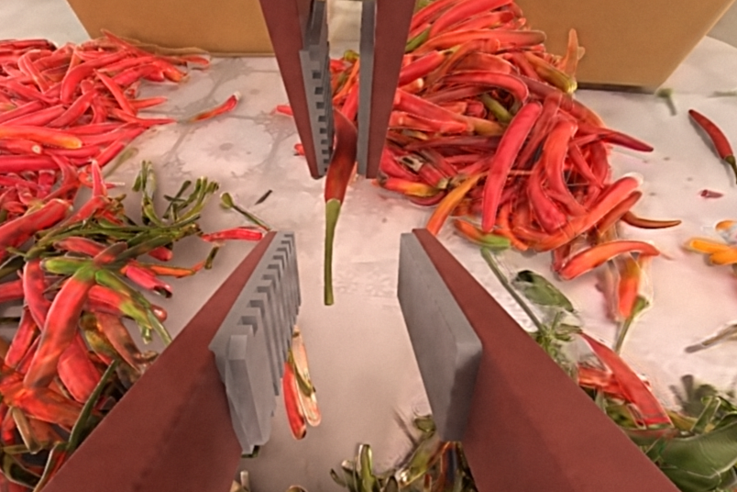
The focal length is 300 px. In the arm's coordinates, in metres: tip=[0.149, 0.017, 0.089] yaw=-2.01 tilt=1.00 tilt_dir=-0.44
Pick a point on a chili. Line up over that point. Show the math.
Chili: pixel (577, 268)
Going straight down, the gripper lands at: (348, 360)
Error right in the picture ≈ 0.136 m
Error up in the picture ≈ 0.049 m
Picture right, in the arm's axes = (cos(yaw), sin(yaw)) = (cos(-2.01), sin(-2.01)) = (-0.425, -0.905)
Picture up, in the arm's axes = (-sin(yaw), cos(yaw)) = (0.905, -0.425)
Move = error right × picture right + error up × picture up = 0.136 × (-0.425, -0.905) + 0.049 × (0.905, -0.425) = (-0.013, -0.144) m
Target = tip + move = (0.149, 0.017) + (-0.013, -0.144) = (0.136, -0.127) m
Distance to move = √((-0.013)² + (-0.144)²) = 0.145 m
Lined up to begin with (within 0.02 m)? 0.145 ≥ 0.02, so no
